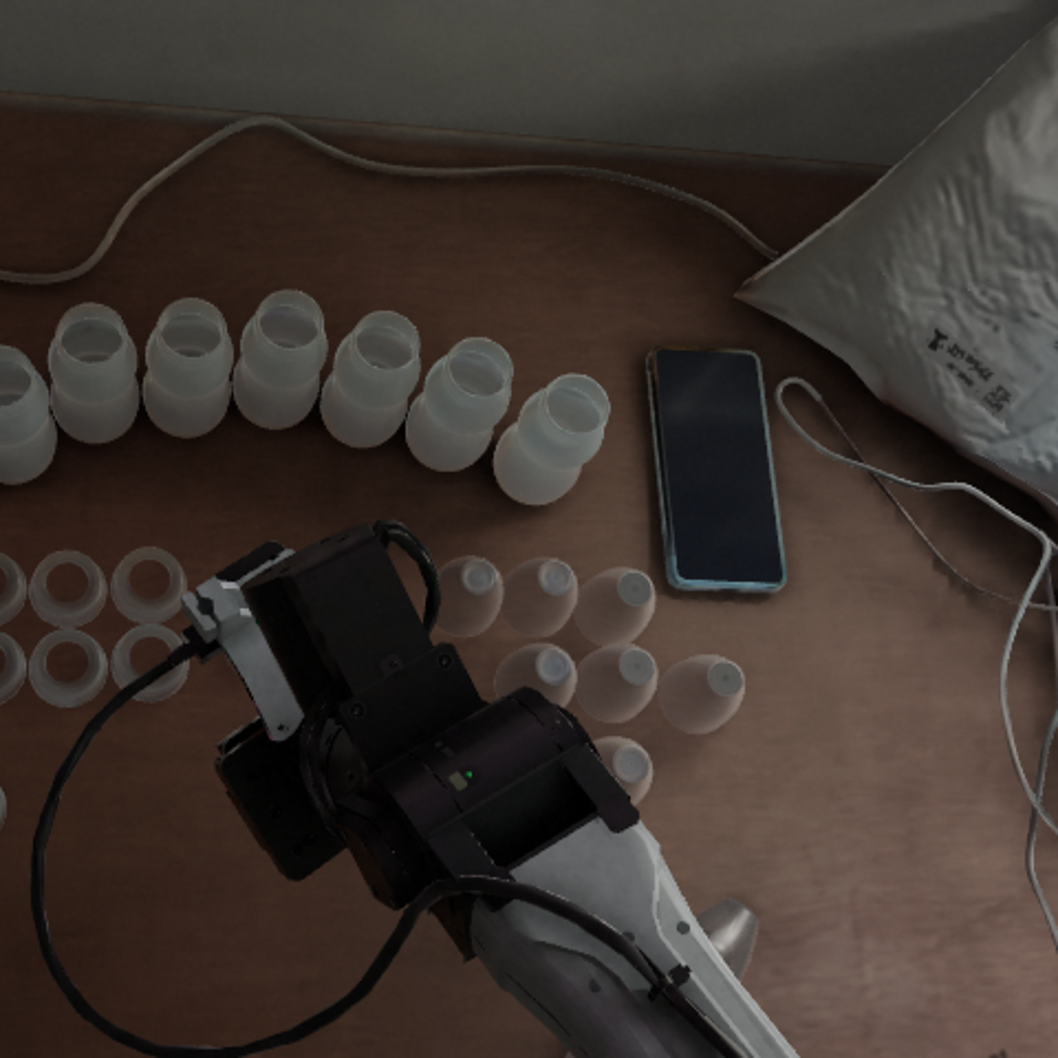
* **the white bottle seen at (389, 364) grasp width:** 45 millimeters
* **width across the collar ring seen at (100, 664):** 44 millimeters
